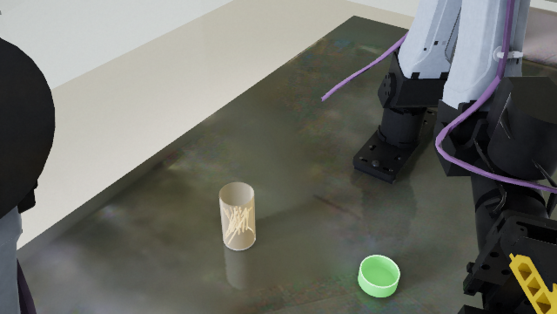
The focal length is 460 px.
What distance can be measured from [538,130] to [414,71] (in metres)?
0.272

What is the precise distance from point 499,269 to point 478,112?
15.9 centimetres

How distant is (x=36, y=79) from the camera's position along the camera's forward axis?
15.3cm

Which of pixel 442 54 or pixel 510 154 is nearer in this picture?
pixel 510 154

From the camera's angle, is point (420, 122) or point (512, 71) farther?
point (420, 122)

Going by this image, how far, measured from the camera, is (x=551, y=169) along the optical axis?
37.4 cm

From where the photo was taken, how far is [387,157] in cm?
69.8

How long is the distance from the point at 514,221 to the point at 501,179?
0.076 m

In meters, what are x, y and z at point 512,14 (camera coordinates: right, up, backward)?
(0.203, 0.124, -0.405)

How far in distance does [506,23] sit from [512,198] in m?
0.154

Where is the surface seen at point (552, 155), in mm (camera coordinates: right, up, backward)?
(213, 1, -362)

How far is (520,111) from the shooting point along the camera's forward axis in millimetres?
355

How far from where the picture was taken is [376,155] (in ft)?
2.301

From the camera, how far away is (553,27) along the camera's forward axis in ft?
3.258

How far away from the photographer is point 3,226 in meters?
0.173

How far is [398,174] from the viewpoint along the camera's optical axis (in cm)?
67.8

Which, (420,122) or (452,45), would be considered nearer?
(452,45)
